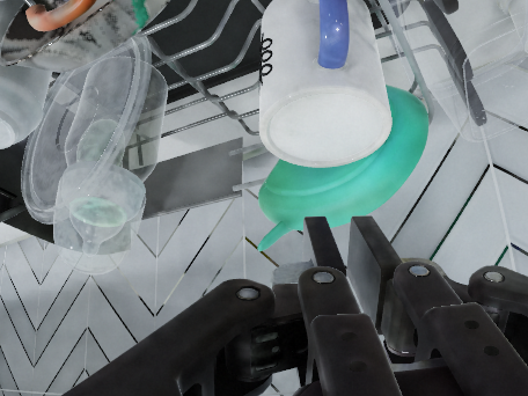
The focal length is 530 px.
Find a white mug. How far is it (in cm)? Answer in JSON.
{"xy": [309, 101], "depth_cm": 29.6}
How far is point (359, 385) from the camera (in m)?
0.077
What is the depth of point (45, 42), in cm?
30.1
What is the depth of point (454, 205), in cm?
48.0
